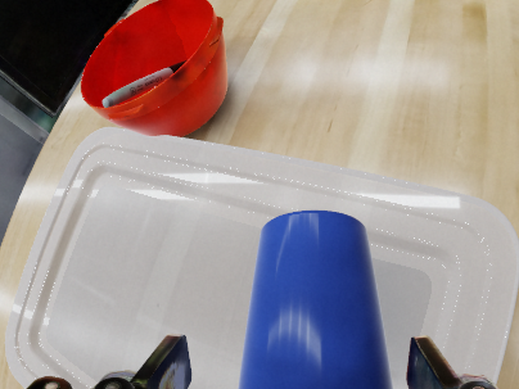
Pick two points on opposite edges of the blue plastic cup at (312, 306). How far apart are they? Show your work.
Actual size ≈ 6.5 cm
Edge pixels: (249, 306), (379, 306)
Size in the image = 379 - 249 = 130 px
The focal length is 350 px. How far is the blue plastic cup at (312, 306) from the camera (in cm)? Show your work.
Depth = focal length * actual size / size in the image = 350 * 6.5 / 130 = 17.5 cm
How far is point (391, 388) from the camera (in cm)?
15.3
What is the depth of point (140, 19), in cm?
29.2
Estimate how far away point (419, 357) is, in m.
0.109
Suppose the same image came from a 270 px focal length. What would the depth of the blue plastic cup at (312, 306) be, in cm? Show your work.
Depth = focal length * actual size / size in the image = 270 * 6.5 / 130 = 13.5 cm
